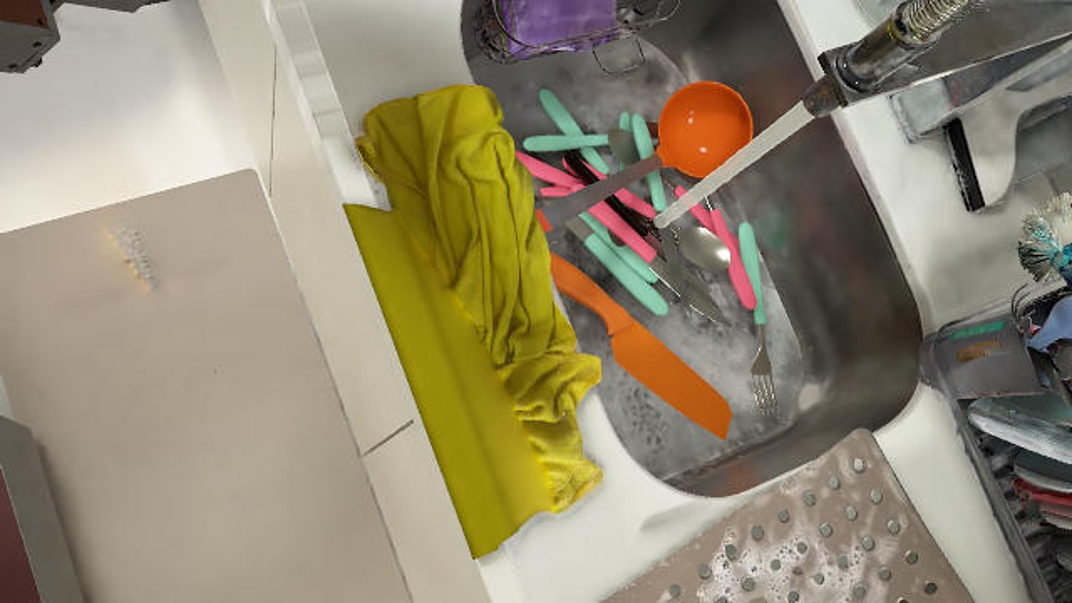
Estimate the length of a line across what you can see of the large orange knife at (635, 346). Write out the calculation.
Actual span ≈ 4.5 cm
Edges: (620, 365), (649, 331)
Span in the image = √((649 - 620)² + (365 - 331)²) = 45 px
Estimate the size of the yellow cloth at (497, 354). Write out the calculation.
Actual span ≈ 33.0 cm
Edges: (402, 97), (557, 514)
Span in the image = √((557 - 402)² + (514 - 97)²) = 445 px
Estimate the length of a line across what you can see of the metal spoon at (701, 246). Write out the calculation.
Actual span ≈ 6.4 cm
Edges: (675, 233), (730, 261)
Span in the image = √((730 - 675)² + (261 - 233)²) = 62 px
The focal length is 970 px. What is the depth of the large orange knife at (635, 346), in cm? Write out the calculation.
Distance = focal length × actual span / span in the image = 970 × 4.5 / 45 = 97.0 cm
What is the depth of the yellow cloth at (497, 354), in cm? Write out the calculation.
Distance = focal length × actual span / span in the image = 970 × 33.0 / 445 = 71.9 cm
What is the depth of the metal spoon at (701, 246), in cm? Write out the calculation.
Distance = focal length × actual span / span in the image = 970 × 6.4 / 62 = 100.1 cm
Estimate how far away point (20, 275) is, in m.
1.469
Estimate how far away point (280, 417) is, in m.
1.525
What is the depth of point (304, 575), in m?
1.483
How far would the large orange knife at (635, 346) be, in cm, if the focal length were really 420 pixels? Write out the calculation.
Distance = focal length × actual span / span in the image = 420 × 4.5 / 45 = 42.0 cm
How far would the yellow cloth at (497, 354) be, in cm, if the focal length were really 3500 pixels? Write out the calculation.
Distance = focal length × actual span / span in the image = 3500 × 33.0 / 445 = 259.6 cm
